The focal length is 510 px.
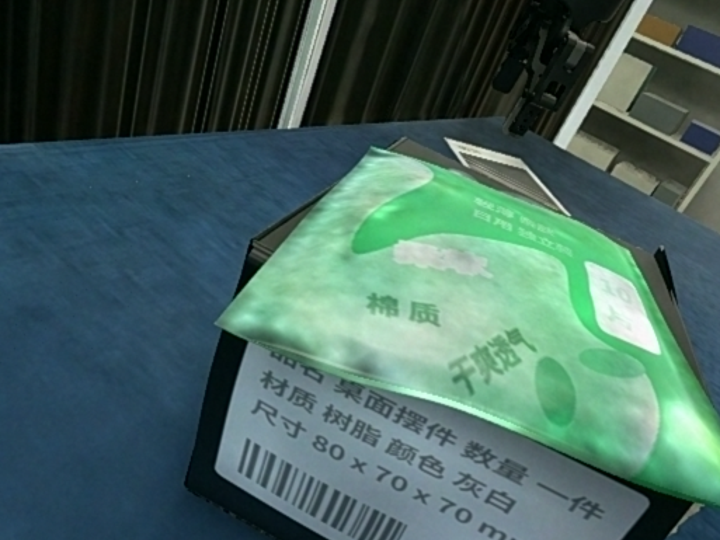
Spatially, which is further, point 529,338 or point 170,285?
point 170,285

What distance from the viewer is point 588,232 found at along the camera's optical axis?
13.8 centimetres

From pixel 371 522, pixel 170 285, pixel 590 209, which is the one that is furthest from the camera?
pixel 590 209

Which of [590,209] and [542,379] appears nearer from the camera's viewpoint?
[542,379]

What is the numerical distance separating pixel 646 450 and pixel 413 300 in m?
0.043

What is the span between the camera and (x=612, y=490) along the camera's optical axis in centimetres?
9.4

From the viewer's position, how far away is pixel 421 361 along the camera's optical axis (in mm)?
79

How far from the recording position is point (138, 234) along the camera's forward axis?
0.228m

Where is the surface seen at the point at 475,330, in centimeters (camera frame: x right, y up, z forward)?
(2.0, -1.0, 8.7)

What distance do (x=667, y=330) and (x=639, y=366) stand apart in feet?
0.093

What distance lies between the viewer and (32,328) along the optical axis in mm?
175

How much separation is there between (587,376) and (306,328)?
4.8 centimetres

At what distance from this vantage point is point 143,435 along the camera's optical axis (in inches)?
6.18

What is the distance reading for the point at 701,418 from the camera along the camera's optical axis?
8.6 cm

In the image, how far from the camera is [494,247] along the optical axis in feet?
0.365

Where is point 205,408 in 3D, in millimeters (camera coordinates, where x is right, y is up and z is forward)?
(-35, -32, 125)

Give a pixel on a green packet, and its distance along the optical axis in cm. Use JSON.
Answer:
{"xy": [500, 326], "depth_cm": 8.9}

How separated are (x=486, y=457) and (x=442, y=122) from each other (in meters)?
0.491
